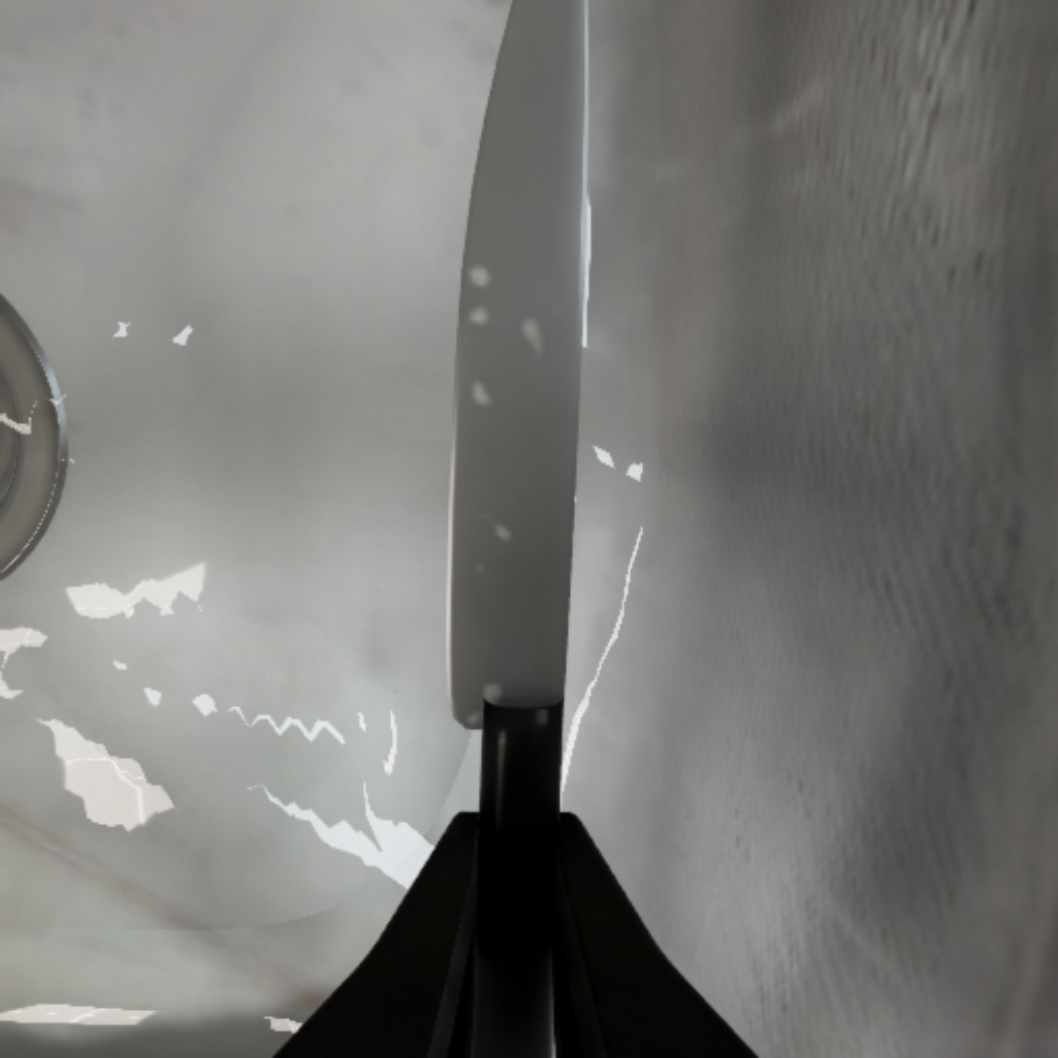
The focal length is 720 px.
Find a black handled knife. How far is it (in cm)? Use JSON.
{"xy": [519, 674], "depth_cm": 9.0}
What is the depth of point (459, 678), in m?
0.090
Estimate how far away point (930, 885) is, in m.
0.099
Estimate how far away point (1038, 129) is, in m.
0.089
